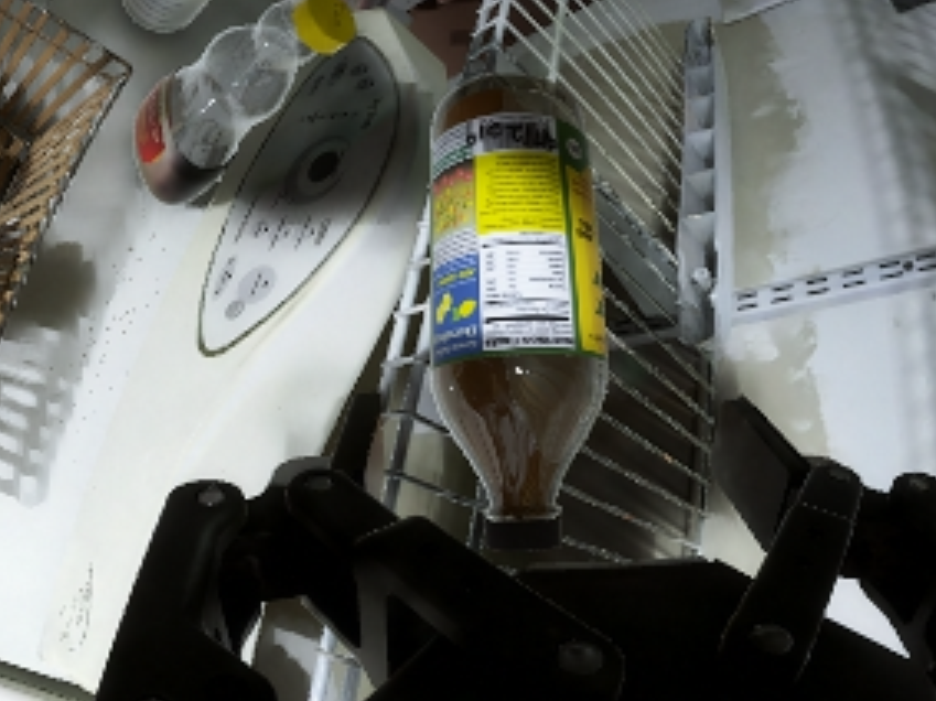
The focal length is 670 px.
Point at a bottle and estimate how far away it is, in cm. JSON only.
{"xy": [534, 295], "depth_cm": 23.3}
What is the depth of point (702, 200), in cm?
54.1
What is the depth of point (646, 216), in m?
0.672
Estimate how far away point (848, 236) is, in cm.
49.8
